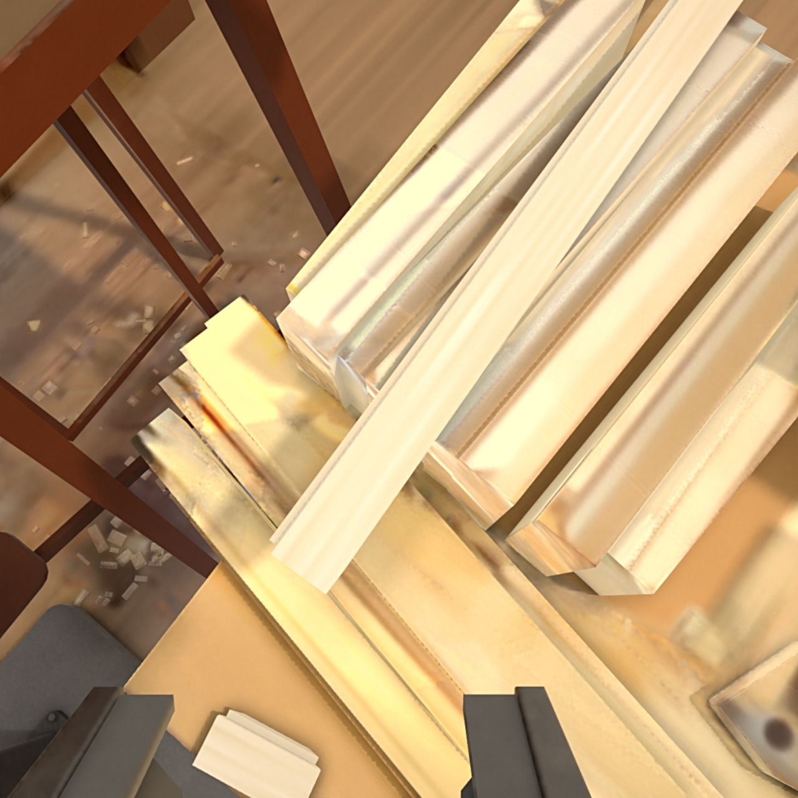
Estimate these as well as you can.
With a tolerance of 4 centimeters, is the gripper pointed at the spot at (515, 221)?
No
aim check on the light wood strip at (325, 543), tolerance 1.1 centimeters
No
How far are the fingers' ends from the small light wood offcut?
20.8 centimeters
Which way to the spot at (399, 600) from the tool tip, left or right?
Right
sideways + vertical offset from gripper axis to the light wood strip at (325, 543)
1.1 centimeters to the left and 1.9 centimeters down
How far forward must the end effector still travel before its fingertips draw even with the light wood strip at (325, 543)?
10.6 centimeters
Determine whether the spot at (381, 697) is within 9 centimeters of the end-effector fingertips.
No
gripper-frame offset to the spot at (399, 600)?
1.2 centimeters to the right, 6.9 centimeters down and 16.0 centimeters forward
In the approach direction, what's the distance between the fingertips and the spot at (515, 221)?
16.3 centimeters
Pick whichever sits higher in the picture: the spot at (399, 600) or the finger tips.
The spot at (399, 600)
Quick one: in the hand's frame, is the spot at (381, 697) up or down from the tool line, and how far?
10.6 centimeters down
